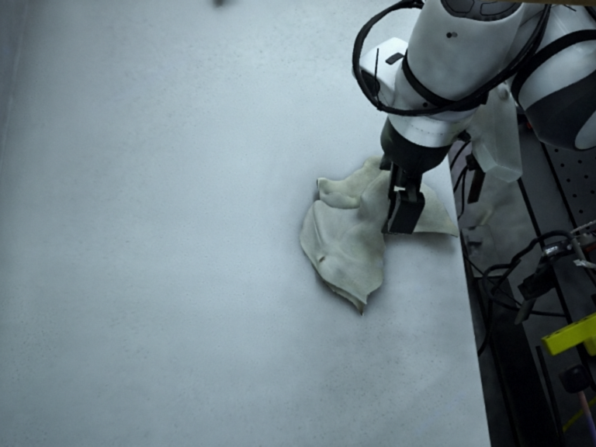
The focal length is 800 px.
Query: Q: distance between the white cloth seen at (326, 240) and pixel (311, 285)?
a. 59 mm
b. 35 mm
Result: a.
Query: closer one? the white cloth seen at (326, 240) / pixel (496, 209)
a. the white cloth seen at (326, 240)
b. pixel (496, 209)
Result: a.
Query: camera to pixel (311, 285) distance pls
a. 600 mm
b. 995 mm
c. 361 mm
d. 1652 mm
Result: b.
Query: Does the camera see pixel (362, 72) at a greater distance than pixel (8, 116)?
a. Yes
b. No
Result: b.
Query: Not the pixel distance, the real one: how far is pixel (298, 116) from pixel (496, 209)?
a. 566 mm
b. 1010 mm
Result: b.
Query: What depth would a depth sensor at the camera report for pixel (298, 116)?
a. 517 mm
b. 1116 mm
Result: b.
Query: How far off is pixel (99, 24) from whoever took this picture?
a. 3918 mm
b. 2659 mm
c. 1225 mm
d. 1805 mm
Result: c.
